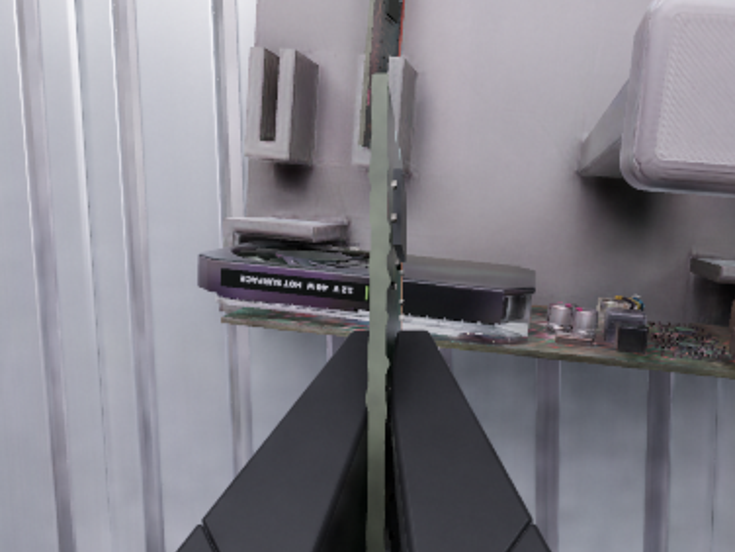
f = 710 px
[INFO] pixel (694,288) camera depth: 0.233 meters.
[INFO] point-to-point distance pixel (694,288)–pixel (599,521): 0.093 meters.
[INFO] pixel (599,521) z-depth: 0.255 meters.
